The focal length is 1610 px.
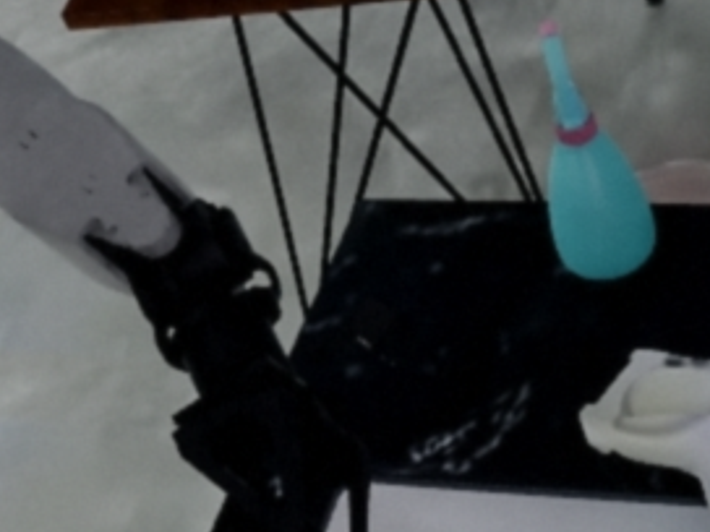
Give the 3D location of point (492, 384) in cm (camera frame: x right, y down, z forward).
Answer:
(10.6, 9.2, 124.7)

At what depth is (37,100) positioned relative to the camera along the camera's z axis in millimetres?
1114

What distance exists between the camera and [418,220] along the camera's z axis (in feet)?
4.613

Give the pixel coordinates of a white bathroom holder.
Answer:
(695, 444)

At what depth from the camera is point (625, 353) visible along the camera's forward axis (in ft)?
4.026

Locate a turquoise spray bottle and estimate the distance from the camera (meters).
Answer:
(604, 212), 1.237 meters

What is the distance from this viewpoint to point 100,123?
1.062 meters

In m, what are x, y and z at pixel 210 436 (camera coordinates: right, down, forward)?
(-0.078, 0.094, 0.901)

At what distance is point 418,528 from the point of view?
1244 mm

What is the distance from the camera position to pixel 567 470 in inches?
45.88

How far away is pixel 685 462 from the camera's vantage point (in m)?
1.086

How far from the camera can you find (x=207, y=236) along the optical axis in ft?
3.274
